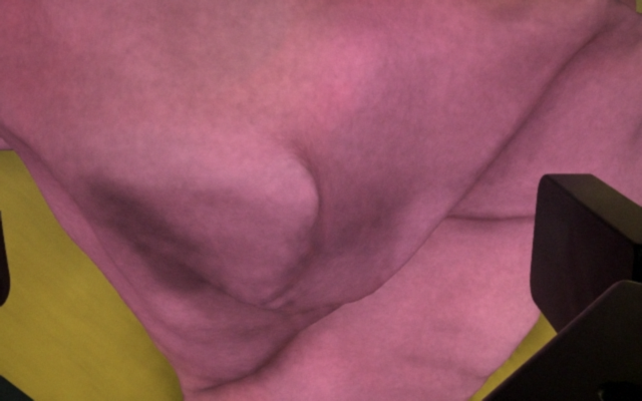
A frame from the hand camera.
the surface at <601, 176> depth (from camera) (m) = 0.186
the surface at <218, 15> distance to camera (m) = 0.133
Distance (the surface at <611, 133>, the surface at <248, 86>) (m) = 0.103
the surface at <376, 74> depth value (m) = 0.136
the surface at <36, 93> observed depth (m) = 0.137
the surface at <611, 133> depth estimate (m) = 0.181
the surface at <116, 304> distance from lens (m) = 0.228
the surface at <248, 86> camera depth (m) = 0.128
